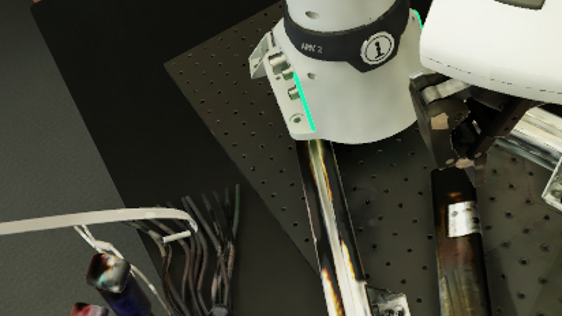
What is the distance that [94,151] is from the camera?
2256 millimetres

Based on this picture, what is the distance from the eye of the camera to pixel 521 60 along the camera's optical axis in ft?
0.911

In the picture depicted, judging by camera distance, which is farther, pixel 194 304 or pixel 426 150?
pixel 426 150

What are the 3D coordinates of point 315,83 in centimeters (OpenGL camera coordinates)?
(3.5, 7.5, -73.0)

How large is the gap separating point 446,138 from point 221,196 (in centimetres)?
47.9

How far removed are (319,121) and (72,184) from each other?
1.568m

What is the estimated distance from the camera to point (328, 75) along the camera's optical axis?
71.8cm

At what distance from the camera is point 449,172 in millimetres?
747

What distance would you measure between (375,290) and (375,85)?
19.9 centimetres

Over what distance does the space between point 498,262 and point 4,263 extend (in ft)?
5.457

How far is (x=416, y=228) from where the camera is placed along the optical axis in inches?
29.36

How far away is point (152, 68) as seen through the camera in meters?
1.052

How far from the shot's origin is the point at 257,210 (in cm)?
82.8

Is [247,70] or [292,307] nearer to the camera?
[292,307]

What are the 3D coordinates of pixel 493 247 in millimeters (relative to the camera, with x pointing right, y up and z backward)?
(204, -86, -711)

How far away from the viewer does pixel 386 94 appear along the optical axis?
0.732 meters

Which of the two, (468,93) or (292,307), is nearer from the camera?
(468,93)
